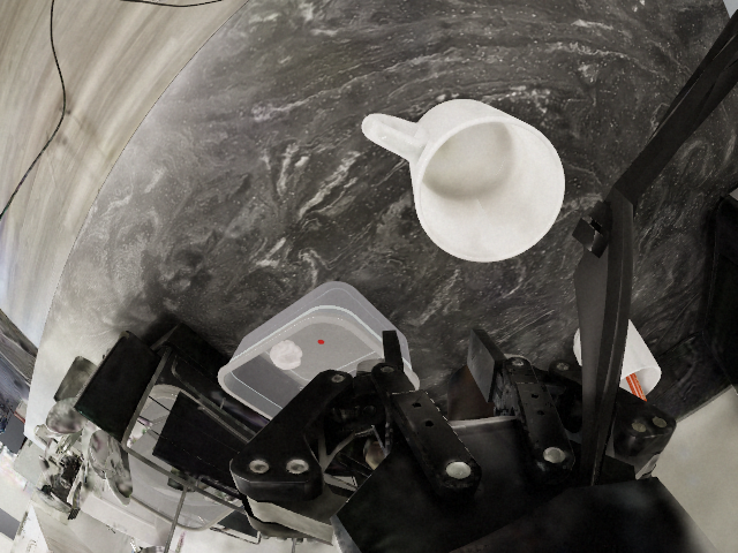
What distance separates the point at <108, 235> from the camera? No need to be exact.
28 cm
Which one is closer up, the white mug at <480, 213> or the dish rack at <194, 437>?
the white mug
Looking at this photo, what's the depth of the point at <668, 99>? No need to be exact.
17 cm
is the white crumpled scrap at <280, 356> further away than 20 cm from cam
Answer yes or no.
yes
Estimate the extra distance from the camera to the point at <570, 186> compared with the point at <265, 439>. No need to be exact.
15 cm
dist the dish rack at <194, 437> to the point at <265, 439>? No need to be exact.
30 cm
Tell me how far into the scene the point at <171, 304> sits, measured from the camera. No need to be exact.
34 cm
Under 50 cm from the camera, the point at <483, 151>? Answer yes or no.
yes
